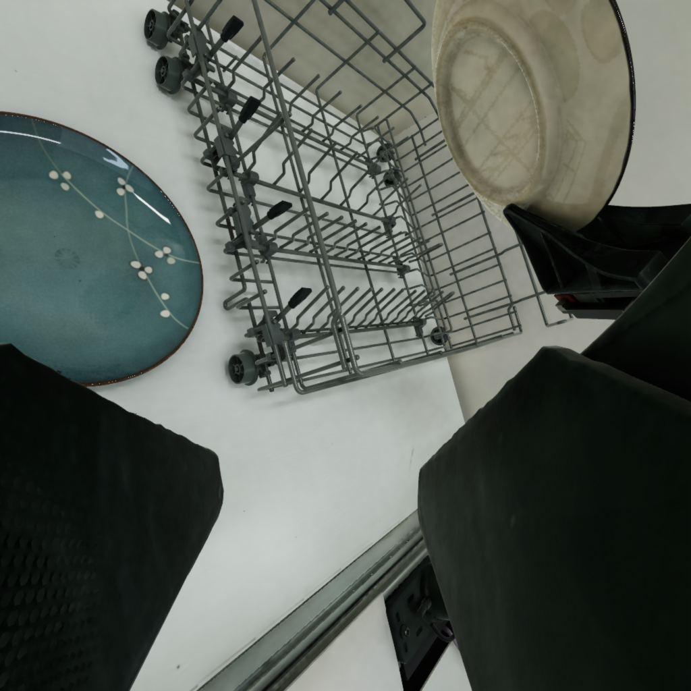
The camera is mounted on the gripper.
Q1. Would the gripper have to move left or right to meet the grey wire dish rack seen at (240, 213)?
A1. Pretty sure it's left.

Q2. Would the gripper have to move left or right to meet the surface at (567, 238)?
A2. Pretty sure it's right.

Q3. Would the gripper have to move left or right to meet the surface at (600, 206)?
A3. Pretty sure it's right.

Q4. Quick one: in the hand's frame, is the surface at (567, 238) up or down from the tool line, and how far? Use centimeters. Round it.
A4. It's 4cm up.

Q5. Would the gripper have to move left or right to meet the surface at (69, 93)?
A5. Pretty sure it's left.

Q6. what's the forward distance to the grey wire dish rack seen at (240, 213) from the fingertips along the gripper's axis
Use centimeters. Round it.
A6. 31cm in the pointing direction.

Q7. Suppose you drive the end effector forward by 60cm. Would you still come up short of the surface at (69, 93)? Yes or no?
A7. no

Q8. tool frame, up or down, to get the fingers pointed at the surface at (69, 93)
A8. The gripper should go up.

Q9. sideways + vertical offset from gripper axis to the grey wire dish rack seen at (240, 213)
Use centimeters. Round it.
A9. You'd move 9cm left and 6cm up.

